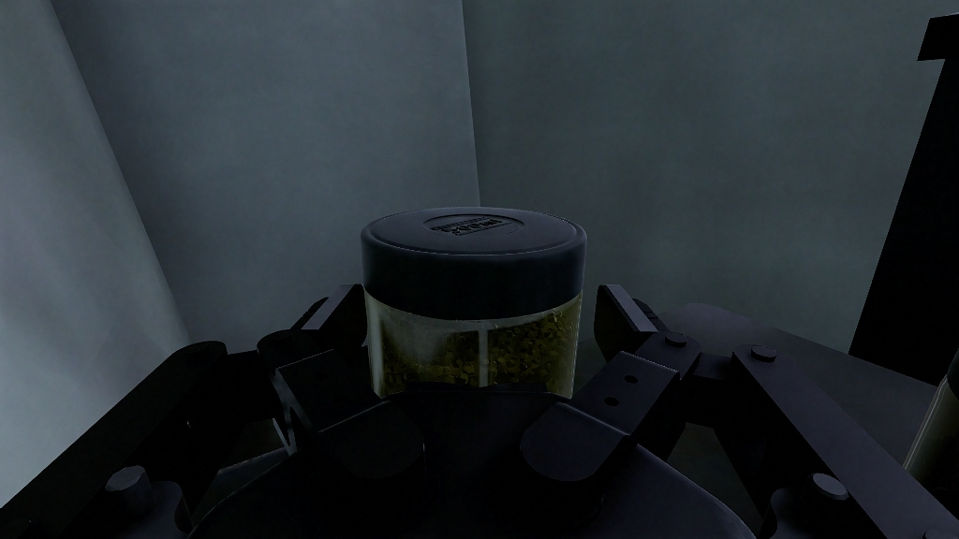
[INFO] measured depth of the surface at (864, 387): 248 mm
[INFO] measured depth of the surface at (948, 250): 267 mm
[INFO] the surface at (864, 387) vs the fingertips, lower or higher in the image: lower
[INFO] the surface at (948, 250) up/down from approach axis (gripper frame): down by 15 mm
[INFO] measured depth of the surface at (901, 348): 300 mm
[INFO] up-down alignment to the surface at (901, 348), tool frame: down by 93 mm
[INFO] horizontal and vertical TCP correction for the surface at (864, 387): right by 235 mm, down by 89 mm
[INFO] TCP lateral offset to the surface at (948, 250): right by 307 mm
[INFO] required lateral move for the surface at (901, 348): right
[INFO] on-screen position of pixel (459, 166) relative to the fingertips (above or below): above
